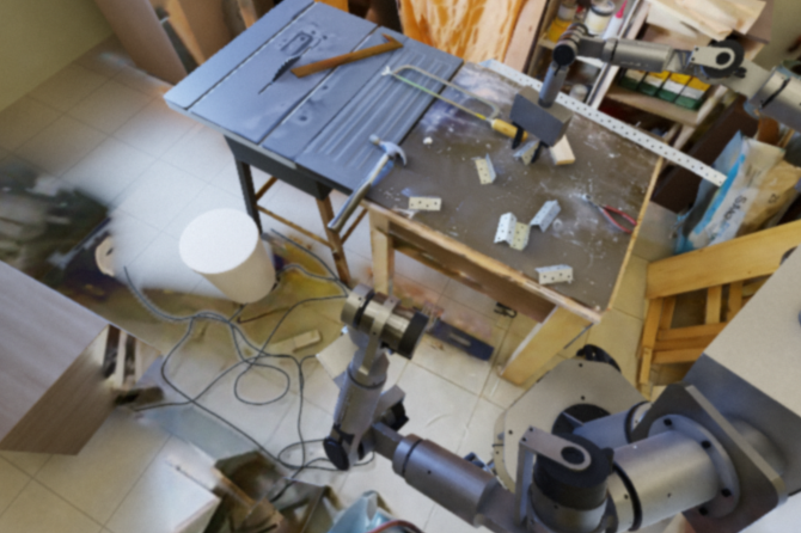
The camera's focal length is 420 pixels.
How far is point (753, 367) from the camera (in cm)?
50.4
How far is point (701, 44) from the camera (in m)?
1.566
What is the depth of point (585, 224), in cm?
107.1
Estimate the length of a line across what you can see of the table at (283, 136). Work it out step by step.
Real size ≈ 86.1 cm
Edge pixels: (246, 208), (348, 13)
Apparent size = sqrt((348 - 246)^2 + (208 - 13)^2) = 220 px
